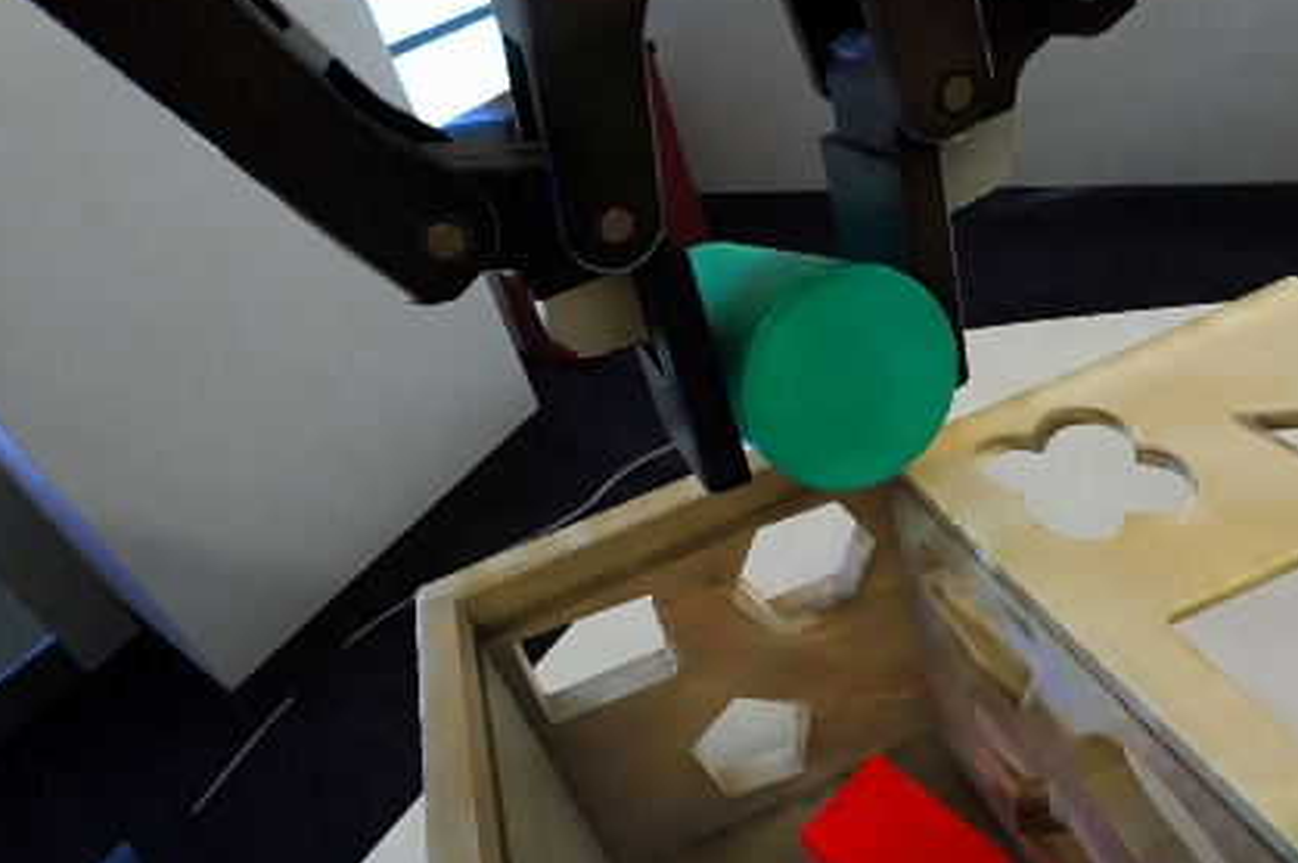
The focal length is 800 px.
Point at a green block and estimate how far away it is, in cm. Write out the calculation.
Location: (858, 389)
Endpoints: (810, 254), (872, 483)
Size in the image = √((872 - 810)² + (483 - 254)²) = 237 px
Physical size ≈ 3.1 cm
Depth = focal length · physical size / size in the image = 800 · 3.1 / 237 = 10.5 cm
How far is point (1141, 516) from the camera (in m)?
0.175
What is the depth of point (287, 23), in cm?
8.9
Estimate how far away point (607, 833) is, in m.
0.253
